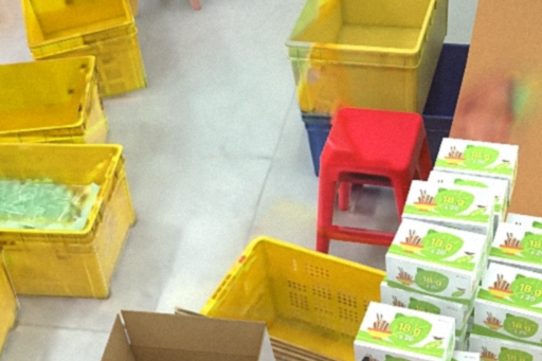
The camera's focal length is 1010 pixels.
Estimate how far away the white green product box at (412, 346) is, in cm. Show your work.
Real size ≈ 15.3 cm
Opposite edges: (357, 333), (451, 355)
Size in the image = sqrt((451 - 357)^2 + (355 - 333)^2) = 97 px
Distance = focal length * real size / size in the image = 1010 * 15.3 / 97 = 159.3 cm
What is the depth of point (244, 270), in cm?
257.5
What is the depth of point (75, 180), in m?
3.275
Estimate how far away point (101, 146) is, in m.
3.153
